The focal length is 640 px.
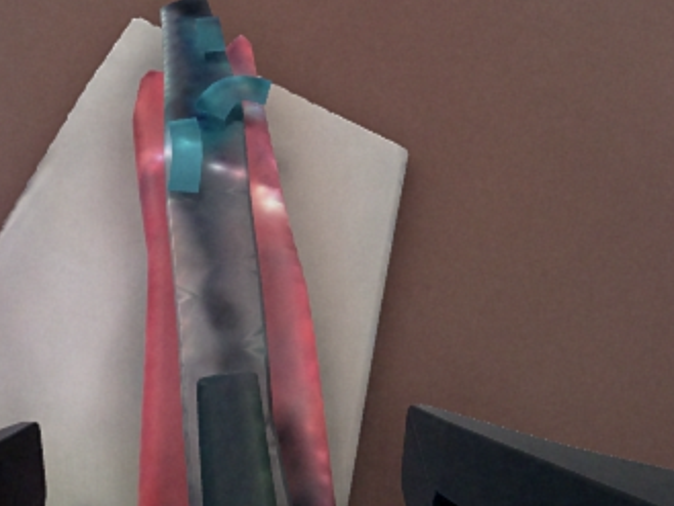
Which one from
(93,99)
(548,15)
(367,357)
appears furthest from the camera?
(548,15)

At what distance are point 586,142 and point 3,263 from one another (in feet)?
0.490

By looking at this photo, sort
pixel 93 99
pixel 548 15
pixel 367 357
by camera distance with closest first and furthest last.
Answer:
pixel 367 357 < pixel 93 99 < pixel 548 15

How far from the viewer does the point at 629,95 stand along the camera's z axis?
0.197 metres

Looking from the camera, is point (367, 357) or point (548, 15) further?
point (548, 15)

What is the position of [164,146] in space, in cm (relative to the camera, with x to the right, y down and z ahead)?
(-3.7, -2.3, 13.4)

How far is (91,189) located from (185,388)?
65 mm

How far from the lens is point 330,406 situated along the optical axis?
0.124 meters

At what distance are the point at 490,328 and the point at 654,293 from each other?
40 mm

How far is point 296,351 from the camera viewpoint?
0.112m

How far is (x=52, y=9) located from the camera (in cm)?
18.6

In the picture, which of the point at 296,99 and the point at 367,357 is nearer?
the point at 367,357

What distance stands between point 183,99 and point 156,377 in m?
0.069

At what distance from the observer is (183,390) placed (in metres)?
0.102

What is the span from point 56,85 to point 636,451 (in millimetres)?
163

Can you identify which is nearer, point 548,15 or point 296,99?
point 296,99

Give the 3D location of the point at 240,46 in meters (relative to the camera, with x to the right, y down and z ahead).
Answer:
(-0.025, -0.051, 0.160)

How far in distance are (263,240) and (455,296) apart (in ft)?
0.159

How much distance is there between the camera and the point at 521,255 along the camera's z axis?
6.25 inches

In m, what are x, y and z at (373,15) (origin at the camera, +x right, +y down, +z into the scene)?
(0.009, -0.072, 0.204)

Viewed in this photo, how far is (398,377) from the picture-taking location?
135mm

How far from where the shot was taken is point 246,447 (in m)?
0.094

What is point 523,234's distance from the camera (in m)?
0.162
